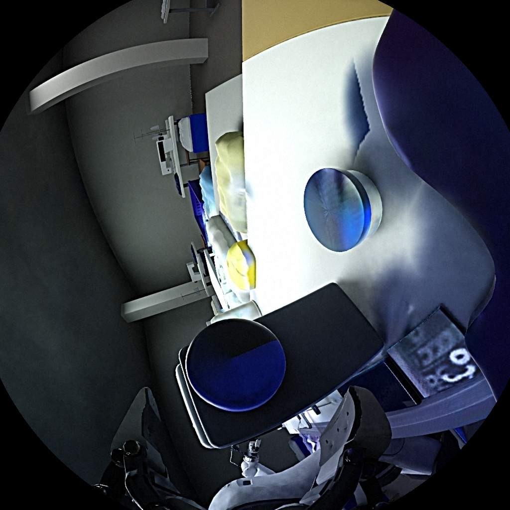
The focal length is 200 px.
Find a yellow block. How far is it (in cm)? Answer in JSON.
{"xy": [241, 268], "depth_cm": 48.6}
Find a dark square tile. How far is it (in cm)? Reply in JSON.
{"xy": [438, 371], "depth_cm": 9.7}
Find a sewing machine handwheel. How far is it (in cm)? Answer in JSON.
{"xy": [248, 375], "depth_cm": 11.1}
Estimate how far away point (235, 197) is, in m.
0.44
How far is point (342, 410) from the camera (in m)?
0.07
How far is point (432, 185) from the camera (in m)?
0.08
